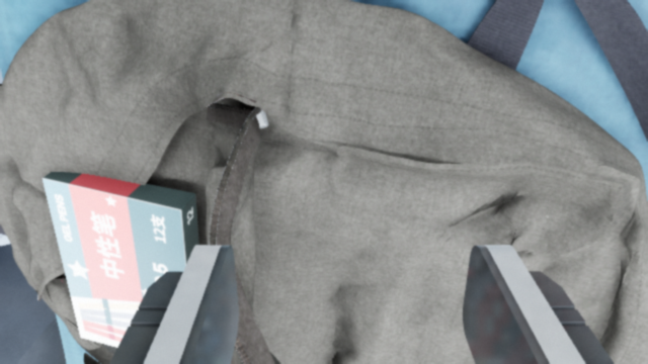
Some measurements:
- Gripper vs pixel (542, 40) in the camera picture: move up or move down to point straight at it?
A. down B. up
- B.
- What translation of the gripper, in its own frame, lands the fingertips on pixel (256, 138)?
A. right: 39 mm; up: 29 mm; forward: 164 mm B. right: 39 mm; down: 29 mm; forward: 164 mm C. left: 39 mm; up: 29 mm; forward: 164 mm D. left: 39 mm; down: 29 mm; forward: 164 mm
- D.
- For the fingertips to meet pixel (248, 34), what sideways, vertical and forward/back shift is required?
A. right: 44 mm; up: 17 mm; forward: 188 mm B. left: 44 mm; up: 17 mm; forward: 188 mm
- B.
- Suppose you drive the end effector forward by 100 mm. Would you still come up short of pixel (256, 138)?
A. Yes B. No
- A.
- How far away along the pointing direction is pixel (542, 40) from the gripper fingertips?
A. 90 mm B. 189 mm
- B.
